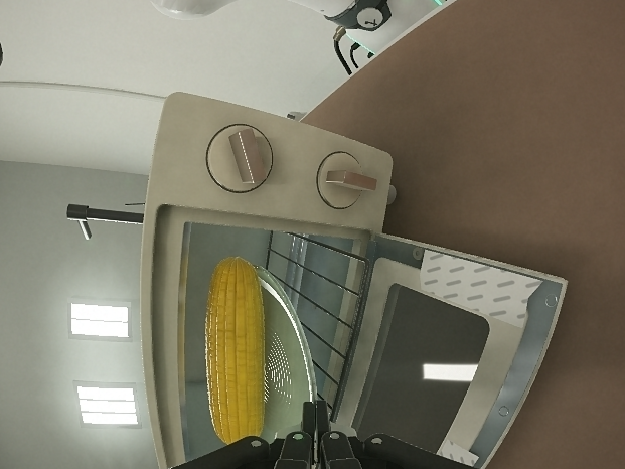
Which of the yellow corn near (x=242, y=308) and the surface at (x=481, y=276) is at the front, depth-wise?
The surface at (x=481, y=276) sits closer.
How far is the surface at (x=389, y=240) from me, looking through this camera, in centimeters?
21.4 cm from the camera.
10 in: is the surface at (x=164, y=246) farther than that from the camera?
No.
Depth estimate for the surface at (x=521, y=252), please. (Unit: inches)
The camera is 6.2 in from the surface at (x=521, y=252).
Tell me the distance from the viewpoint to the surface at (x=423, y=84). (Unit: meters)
Roughly 0.236 m from the viewpoint.
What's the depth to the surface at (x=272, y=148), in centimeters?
17.1 cm or so.
